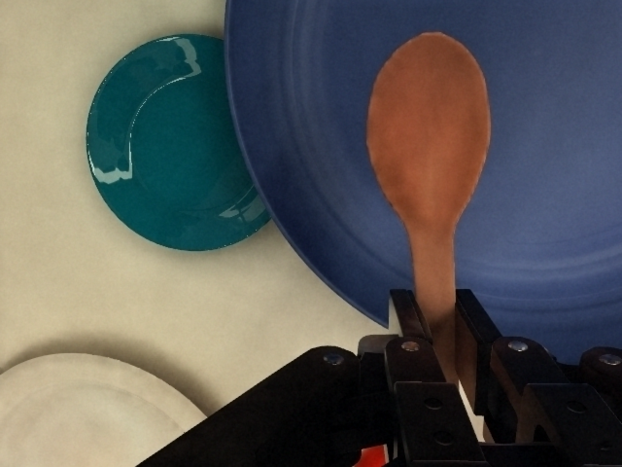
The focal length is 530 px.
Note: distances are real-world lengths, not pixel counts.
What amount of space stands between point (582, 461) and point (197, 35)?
21.8 cm

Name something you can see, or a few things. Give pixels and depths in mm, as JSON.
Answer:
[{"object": "utensil", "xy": [413, 118], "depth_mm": 157}]

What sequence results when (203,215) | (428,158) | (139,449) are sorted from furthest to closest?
(139,449) > (203,215) > (428,158)

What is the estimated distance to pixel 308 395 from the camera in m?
0.108

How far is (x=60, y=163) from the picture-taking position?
0.277m

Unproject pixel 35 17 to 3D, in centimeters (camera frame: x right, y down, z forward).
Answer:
(-13.6, -10.6, 26.2)

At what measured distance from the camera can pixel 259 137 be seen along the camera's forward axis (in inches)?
8.91

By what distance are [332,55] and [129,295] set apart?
0.162 m

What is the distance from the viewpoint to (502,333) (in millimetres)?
230

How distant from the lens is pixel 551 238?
23.3 cm

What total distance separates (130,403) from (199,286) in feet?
0.270

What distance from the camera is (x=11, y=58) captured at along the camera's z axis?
0.884ft

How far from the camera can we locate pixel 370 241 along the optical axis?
244mm

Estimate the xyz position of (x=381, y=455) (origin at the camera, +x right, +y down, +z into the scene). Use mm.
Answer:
(33, 104, 250)

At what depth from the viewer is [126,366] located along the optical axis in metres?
0.275

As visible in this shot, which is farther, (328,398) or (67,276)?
(67,276)

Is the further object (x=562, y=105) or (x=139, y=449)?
(x=139, y=449)

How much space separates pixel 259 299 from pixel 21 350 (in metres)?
0.148
